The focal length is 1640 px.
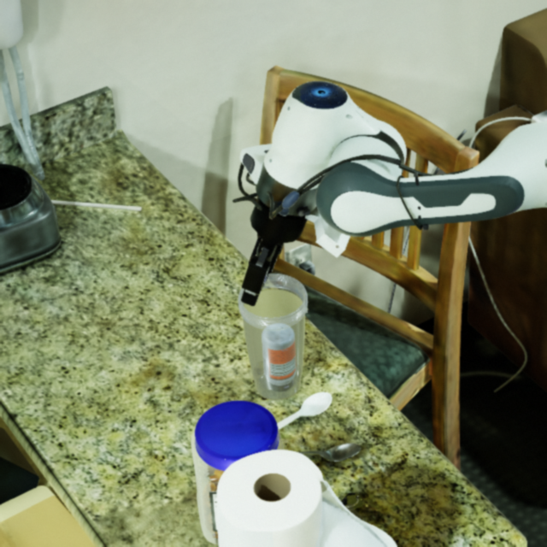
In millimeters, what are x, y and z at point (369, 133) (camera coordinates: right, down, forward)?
(125, -182, 2144)

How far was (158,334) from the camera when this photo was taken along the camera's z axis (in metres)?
2.64

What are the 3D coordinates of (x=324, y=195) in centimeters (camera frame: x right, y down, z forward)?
(6.5, -10.0, 209.3)

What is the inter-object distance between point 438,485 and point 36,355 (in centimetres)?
68.6

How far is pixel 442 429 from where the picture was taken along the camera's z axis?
3234 millimetres

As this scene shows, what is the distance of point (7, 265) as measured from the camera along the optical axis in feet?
9.08

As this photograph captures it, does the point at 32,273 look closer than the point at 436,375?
Yes

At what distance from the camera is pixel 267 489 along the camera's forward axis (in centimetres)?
203.8

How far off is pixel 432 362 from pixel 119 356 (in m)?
0.76

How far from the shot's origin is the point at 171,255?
109.85 inches

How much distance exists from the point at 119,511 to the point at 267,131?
1.01 m

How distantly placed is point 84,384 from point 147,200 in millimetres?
465

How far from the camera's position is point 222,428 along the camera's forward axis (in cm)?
223.6

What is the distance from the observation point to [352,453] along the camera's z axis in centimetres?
241.1

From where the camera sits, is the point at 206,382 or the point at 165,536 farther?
the point at 206,382

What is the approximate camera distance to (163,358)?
8.523 feet
